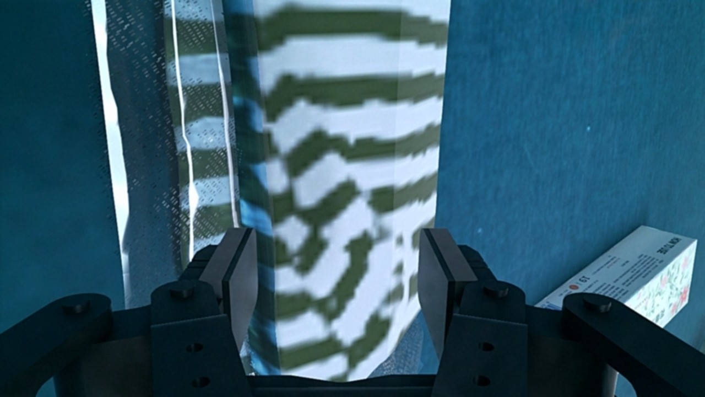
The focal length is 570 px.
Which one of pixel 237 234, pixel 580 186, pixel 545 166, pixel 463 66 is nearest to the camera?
pixel 237 234

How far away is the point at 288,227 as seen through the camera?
18.7 centimetres

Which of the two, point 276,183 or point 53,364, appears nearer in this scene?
point 53,364

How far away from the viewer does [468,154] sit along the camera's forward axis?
29.8 cm

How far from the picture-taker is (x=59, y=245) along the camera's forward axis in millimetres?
173

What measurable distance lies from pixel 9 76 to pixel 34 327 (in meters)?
0.088

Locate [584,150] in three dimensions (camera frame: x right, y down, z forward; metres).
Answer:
(0.155, -0.032, 0.381)

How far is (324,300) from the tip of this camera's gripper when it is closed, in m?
0.050

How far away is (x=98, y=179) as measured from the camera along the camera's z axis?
17.6 cm

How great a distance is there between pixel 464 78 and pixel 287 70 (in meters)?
0.132

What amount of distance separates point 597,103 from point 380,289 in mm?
245

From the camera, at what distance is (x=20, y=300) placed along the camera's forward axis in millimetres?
170

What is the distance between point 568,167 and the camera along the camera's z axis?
37.2cm

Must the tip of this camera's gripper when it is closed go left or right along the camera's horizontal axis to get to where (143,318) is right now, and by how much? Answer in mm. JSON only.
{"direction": "left", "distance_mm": 38}

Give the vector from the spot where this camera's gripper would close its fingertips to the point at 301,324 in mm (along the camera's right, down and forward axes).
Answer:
(-14, 25, 44)

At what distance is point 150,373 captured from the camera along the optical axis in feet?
0.357

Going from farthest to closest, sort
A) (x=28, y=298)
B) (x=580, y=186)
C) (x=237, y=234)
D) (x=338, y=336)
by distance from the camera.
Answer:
1. (x=580, y=186)
2. (x=338, y=336)
3. (x=28, y=298)
4. (x=237, y=234)

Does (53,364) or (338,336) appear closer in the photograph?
(53,364)

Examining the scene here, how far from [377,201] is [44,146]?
107mm

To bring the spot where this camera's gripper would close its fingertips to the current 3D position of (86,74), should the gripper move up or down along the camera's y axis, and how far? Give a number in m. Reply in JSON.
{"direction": "up", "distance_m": 0.055}

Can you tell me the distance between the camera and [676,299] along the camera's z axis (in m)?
0.445

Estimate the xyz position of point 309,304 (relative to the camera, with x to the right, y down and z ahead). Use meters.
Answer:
(-0.015, 0.037, 0.199)

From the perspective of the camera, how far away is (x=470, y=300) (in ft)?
0.363

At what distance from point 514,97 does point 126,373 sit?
260mm

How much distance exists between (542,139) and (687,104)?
22.6 cm

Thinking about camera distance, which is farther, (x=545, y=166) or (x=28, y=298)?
(x=545, y=166)

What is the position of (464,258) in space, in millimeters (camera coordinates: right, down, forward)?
(26, 14, 134)
